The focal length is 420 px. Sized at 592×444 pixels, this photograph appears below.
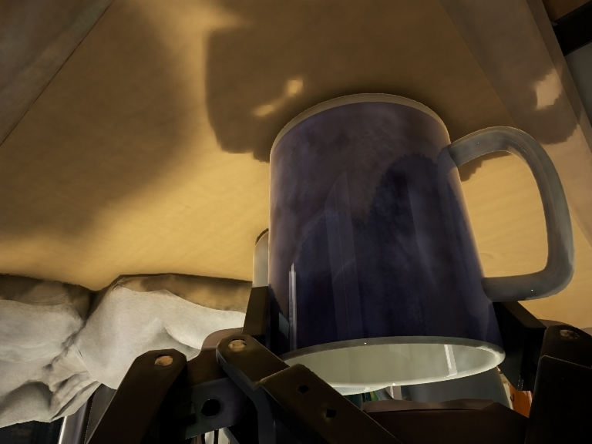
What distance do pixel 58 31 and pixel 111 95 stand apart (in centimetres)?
2.7

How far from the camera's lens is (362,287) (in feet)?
0.388

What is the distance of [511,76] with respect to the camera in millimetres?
152

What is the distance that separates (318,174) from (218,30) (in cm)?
5.6

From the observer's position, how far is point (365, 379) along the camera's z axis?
0.176m

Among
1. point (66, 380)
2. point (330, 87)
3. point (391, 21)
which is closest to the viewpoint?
point (391, 21)

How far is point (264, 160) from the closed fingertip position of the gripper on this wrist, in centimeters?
7.4

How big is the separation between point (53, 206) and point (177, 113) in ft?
0.332

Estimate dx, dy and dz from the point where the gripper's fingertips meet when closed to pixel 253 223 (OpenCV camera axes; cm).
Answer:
(-5.2, -2.8, 6.9)

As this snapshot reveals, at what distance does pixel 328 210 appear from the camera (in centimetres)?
13.4

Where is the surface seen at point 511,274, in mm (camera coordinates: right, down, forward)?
(162, 39, 315)

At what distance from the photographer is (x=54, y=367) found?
336 millimetres

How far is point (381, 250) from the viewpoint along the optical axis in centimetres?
12.3

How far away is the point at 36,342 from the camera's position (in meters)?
0.287

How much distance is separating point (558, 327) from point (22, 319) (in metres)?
0.304

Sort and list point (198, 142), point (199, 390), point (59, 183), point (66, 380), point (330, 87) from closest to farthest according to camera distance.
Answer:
point (199, 390) → point (330, 87) → point (198, 142) → point (59, 183) → point (66, 380)

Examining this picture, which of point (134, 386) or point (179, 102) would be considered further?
point (179, 102)

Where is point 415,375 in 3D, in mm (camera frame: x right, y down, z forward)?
(49, 63, 172)

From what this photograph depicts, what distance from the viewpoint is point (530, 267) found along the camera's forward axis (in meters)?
0.305

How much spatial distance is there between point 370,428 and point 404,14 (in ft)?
0.383

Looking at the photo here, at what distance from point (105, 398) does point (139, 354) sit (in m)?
0.284

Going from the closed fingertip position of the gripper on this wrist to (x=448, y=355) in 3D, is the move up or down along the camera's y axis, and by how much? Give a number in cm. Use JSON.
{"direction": "down", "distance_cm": 2.3}

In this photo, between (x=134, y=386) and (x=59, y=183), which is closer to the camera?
(x=134, y=386)

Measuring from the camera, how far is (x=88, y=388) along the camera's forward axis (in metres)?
0.354

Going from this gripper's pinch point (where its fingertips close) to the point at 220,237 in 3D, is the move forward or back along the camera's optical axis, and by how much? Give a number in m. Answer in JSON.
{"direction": "forward", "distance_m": 0.082}

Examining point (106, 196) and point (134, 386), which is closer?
point (134, 386)

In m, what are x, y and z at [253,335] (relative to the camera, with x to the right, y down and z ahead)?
(-0.012, 0.032, 0.120)
